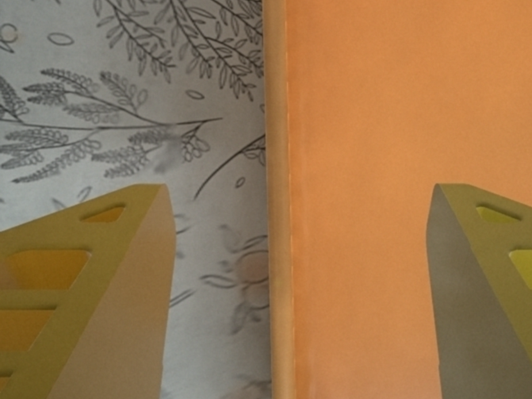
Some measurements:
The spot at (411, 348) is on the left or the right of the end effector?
Right

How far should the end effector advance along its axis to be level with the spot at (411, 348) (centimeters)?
~5.3 centimeters

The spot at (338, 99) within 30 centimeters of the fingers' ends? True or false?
True

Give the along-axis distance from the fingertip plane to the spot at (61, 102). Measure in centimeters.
~10.2 centimeters

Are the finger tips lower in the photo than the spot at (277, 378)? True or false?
False

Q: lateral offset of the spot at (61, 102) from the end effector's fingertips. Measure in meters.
0.081 meters to the left

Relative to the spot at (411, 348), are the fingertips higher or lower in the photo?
Higher

